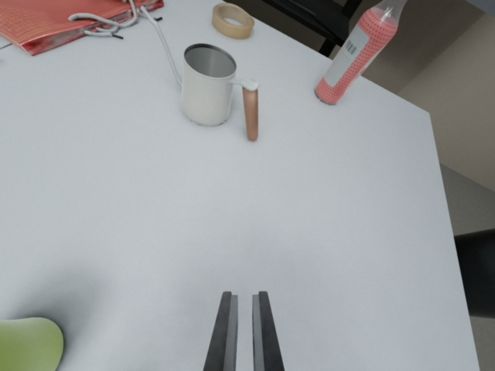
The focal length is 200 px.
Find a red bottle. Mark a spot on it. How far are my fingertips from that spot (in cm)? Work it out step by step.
Where the fingertips would meet: pixel (245, 309), depth ≈ 9.8 cm
Red bottle: pixel (340, 74), depth ≈ 38.7 cm
Ahead = object depth - fingertip depth = 38.7 - 9.8 = 28.9 cm
Right of the fingertips ≈ 18.3 cm
Down from the fingertips ≈ -28.0 cm
Total distance = sqrt(ahead^2 + right^2 + down^2) = sqrt(28.9^2 + 18.3^2 + (-28.0)^2) = 44.2 cm
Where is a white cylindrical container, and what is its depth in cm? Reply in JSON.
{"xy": [220, 67], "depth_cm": 30.8}
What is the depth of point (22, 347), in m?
0.13
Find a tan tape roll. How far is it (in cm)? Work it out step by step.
Position in the image: (230, 31)
Edge pixels: (212, 14), (253, 28)
Size in pixels = sqrt((253 - 212)^2 + (28 - 14)^2) = 43 px
Physical size ≈ 9.6 cm
Depth = focal length * physical size / size in pixels = 200 * 9.6 / 43 = 44.7 cm
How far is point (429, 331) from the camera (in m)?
0.27
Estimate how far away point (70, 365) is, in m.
0.17
